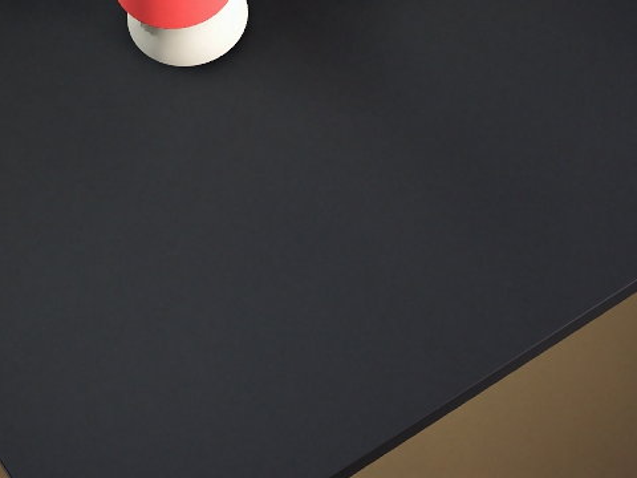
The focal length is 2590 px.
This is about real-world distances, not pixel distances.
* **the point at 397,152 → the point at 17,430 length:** 33cm.
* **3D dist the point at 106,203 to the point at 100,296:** 7cm.
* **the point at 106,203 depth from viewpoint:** 182cm.
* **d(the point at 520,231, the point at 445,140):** 9cm.
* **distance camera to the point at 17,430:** 174cm.
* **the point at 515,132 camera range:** 182cm.
